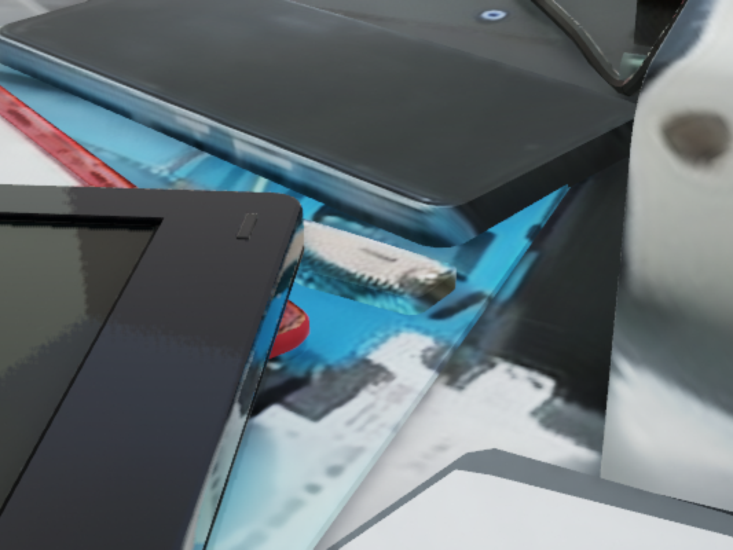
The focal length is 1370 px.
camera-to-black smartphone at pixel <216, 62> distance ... 357 mm.
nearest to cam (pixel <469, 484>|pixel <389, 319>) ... Pixel <469, 484>.
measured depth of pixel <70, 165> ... 310 mm.
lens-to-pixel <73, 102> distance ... 356 mm.
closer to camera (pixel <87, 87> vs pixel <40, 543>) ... Pixel <40, 543>.
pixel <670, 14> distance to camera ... 377 mm.
